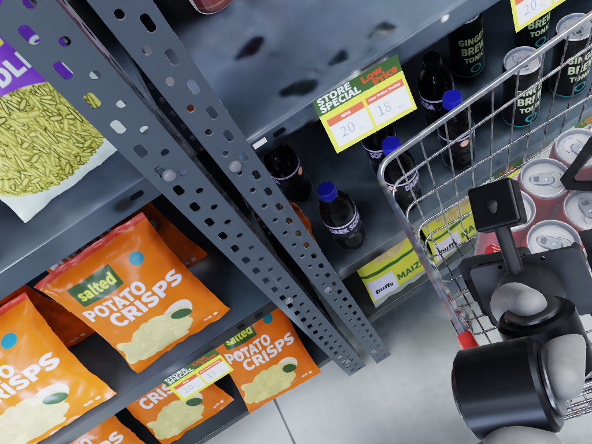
Which is the more distant of the surface at (199, 174) and the shopping cart @ (467, 339)? Format: JSON
Answer:
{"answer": "surface at (199, 174)"}
Give me the direct distance from the orange chip bag @ (108, 293) to the shopping cart @ (467, 339). Use mm. Format: JSON
Answer:
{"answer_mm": 512}
Work out how far the surface at (454, 74) is from the camera's viewpoint. Use mm. Format: JSON
Answer:
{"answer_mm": 1016}
Give the depth of the orange chip bag @ (108, 293) relative to the camera. Use mm. Format: JSON
Answer:
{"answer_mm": 790}
